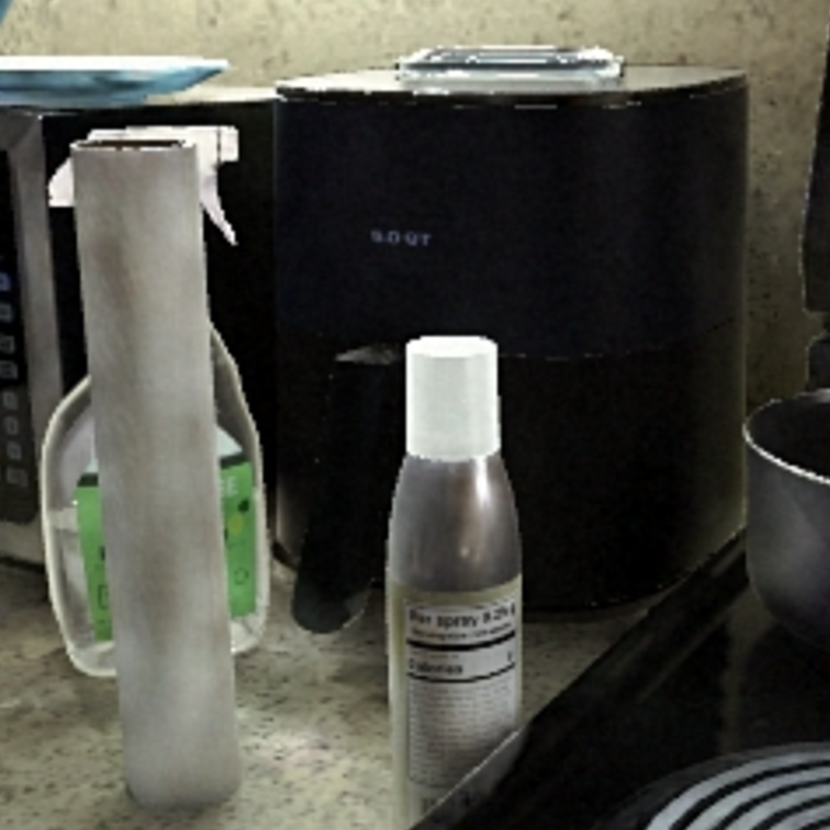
estimated width of the white tube - 4.8 cm.
3D distance between the light blue plate at <113, 75> and the clear lunch box lid at <551, 68> - 23.7 cm.
distance from camera to the light blue plate at <113, 75> - 76.9 cm.
max dimension of the white tube - 28.2 cm.
farther object (the clear lunch box lid | the white tube) - The clear lunch box lid.
